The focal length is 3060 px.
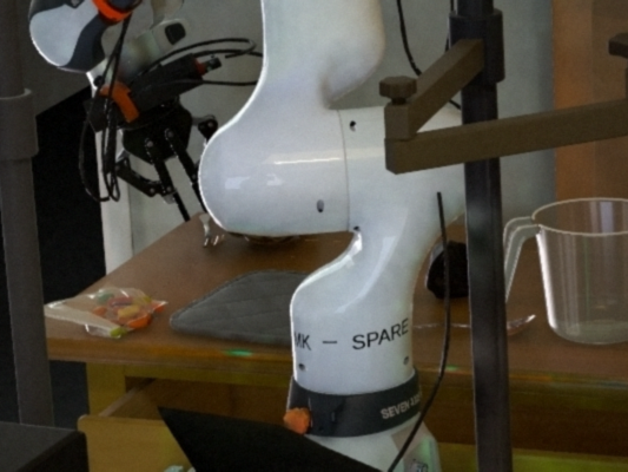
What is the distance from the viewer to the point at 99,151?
3629 millimetres

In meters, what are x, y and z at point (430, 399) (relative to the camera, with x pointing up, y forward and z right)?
(-0.142, 2.658, 0.101)

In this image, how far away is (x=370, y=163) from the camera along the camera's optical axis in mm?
2707

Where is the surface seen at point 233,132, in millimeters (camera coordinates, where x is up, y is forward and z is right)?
(92, 2726, -71)

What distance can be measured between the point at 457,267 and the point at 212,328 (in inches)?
10.50

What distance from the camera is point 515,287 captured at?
3.23 meters

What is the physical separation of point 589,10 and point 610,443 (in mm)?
462

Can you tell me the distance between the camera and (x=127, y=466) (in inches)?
120.60

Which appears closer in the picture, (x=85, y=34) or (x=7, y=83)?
(x=7, y=83)

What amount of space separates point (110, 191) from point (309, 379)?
50.5cm

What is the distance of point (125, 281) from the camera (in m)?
3.33

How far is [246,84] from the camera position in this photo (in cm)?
333.0

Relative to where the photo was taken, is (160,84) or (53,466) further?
(160,84)

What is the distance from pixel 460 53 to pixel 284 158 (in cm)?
36.9

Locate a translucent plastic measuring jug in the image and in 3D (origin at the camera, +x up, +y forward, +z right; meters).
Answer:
(597, 296), at (-0.059, 2.987, 0.277)

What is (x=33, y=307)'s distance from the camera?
2.69 metres

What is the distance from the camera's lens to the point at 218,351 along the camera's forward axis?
307.7cm
